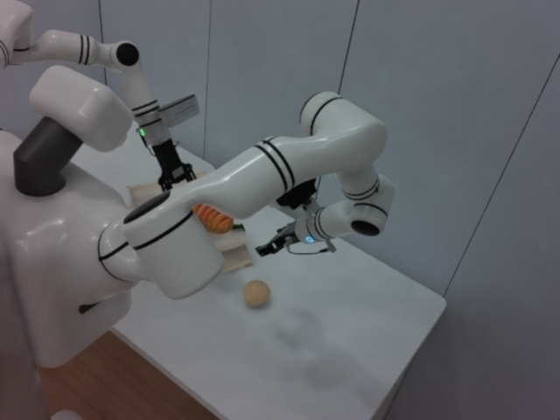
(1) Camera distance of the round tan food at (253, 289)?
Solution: About 1.25 metres.
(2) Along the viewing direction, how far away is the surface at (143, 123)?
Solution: About 1.16 metres.
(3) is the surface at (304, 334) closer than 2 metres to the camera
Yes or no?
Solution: Yes.
